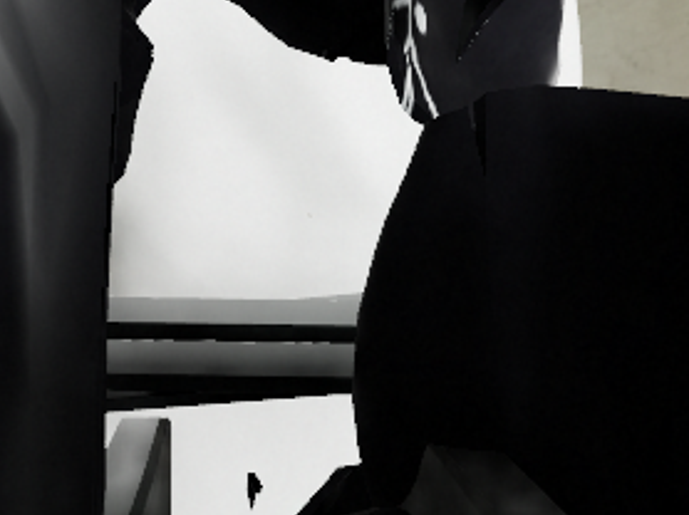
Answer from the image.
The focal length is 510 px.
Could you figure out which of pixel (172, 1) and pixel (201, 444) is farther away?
That's pixel (201, 444).

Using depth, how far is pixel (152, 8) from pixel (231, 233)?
The distance is about 169 millimeters.

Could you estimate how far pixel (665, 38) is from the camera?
About 1143 millimeters from the camera.

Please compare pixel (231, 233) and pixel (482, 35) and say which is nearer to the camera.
pixel (482, 35)

